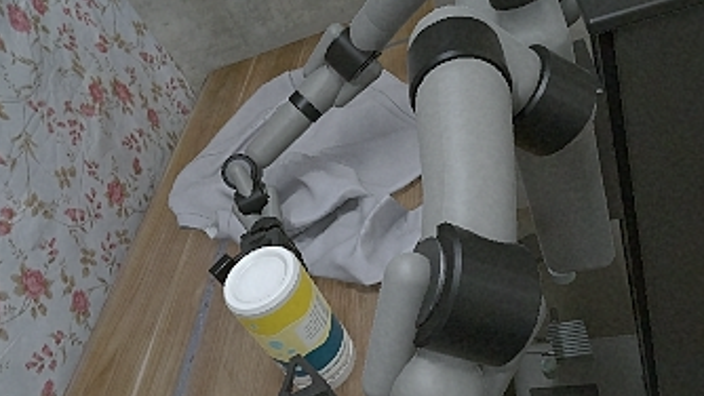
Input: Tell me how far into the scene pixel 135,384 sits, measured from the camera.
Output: 1.01 m from the camera.
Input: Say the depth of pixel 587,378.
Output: Around 1.45 m.
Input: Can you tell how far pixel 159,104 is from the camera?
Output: I'd estimate 1.61 m.
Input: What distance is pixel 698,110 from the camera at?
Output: Its depth is about 0.72 m.
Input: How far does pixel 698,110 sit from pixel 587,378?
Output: They're about 0.91 m apart.
